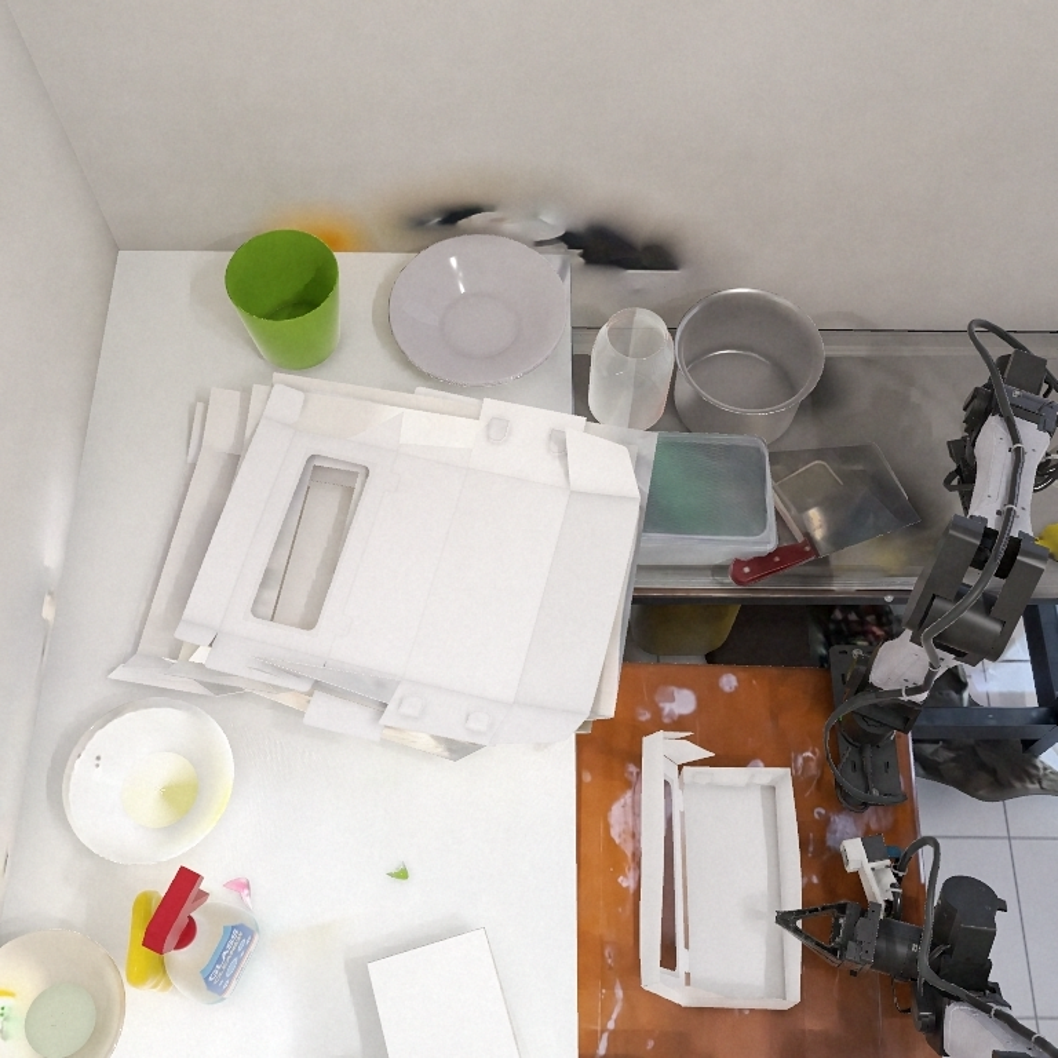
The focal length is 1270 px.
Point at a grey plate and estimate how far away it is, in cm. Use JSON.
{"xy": [504, 327], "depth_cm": 158.5}
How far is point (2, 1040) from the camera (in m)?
1.218
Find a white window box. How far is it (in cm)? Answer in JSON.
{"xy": [729, 894], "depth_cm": 148.1}
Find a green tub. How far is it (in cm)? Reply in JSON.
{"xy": [301, 288], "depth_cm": 158.9}
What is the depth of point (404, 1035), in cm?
118.6
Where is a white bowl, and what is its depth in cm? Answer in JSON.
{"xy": [138, 812], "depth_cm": 132.6}
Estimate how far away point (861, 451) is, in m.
1.623
